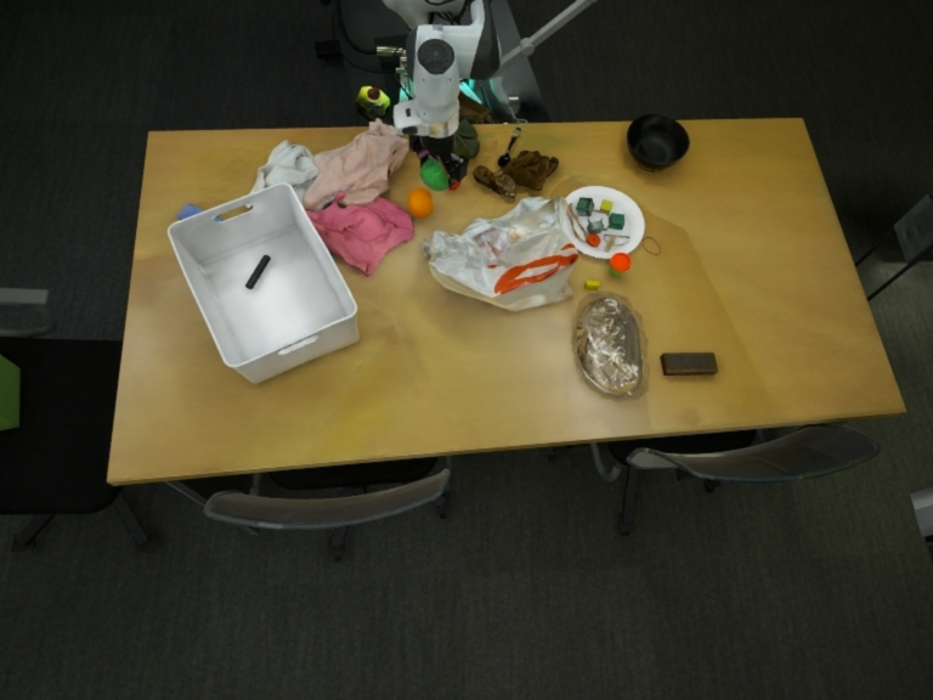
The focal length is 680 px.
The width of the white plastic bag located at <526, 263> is 0.34 m.
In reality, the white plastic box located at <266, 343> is 0.29 m wide.
